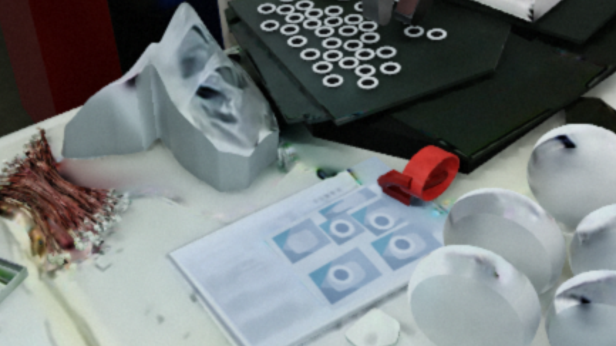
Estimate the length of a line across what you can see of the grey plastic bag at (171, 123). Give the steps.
Real size ≈ 20.8 cm
Edges: (123, 77), (238, 189)
Size in pixels = sqrt((238 - 123)^2 + (189 - 77)^2) = 161 px
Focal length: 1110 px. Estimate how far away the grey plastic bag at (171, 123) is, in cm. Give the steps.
Distance from the camera = focal length * real size / size in pixels = 1110 * 20.8 / 161 = 143.4 cm
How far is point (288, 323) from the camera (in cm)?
119.8
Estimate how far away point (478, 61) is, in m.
1.481
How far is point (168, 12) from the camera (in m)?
1.825
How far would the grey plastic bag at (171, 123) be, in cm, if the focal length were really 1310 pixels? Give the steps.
Distance from the camera = focal length * real size / size in pixels = 1310 * 20.8 / 161 = 169.2 cm
